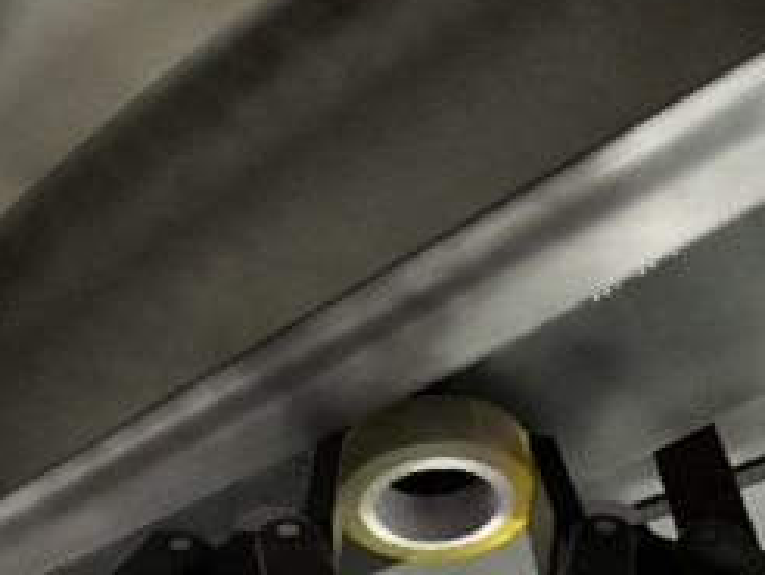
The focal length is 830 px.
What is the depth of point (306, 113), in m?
0.248
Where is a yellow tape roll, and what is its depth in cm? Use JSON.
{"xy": [412, 449], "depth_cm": 16.7}
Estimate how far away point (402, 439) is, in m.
0.169
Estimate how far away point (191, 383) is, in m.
0.175
